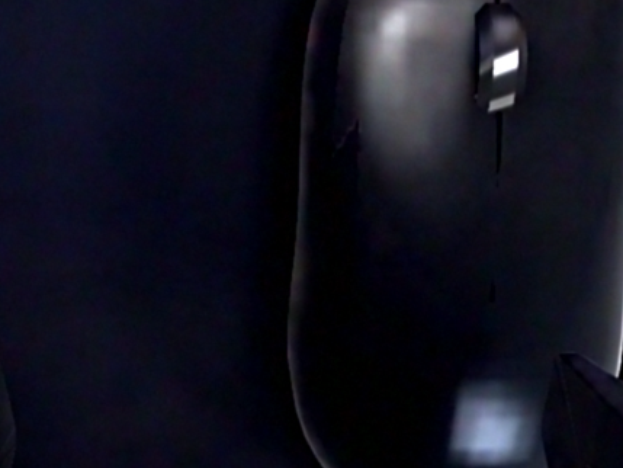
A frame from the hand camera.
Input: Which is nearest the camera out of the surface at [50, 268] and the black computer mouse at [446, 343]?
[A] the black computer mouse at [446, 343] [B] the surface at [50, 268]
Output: A
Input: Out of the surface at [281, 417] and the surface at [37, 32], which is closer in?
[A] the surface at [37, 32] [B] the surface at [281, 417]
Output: A
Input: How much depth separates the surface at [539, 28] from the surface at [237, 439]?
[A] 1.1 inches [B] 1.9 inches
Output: B
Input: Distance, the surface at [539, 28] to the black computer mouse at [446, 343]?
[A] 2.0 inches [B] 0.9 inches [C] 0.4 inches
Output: A
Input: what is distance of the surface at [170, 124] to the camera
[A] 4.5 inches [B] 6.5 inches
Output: B
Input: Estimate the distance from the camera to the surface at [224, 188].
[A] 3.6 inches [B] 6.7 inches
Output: B
